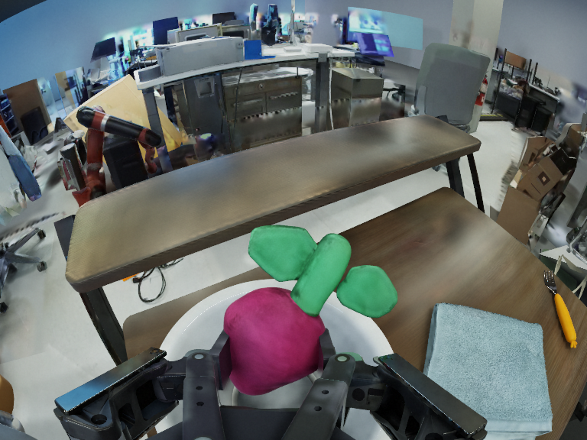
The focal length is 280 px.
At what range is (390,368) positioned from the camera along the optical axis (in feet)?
0.309

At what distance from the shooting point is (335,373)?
96mm

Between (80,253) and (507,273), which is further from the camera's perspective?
(507,273)

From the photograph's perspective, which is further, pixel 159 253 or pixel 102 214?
pixel 102 214

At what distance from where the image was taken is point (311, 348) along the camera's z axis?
0.435ft

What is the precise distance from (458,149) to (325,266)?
364 mm

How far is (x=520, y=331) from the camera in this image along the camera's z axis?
0.798 ft

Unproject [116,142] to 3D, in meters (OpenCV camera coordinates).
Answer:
(-0.919, -0.403, 1.194)

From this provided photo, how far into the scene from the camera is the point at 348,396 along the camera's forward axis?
10.0 cm

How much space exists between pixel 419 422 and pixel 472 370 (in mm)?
238

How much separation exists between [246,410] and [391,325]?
266mm

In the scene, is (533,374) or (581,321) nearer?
(533,374)

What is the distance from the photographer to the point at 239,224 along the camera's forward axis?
0.244m

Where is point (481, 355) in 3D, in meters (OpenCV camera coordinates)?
(0.213, 0.154, 0.237)

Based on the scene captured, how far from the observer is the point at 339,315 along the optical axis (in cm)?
24.6

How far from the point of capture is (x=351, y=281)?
0.143m

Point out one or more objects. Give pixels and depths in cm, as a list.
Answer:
- pink plush radish (270, 321): 13.1 cm
- orange handled fork (569, 335): 23.0 cm

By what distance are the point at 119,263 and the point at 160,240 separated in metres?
0.044
